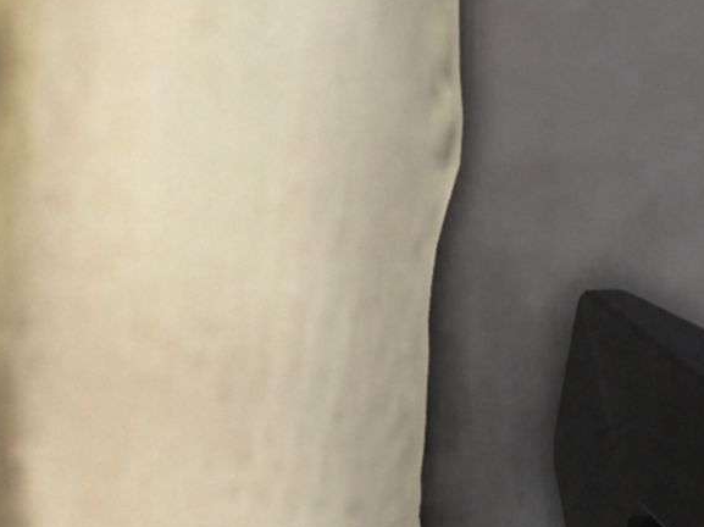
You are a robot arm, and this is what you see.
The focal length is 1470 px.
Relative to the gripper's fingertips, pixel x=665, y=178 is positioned three centimetres to the right, one centimetre up and two centimetres forward.
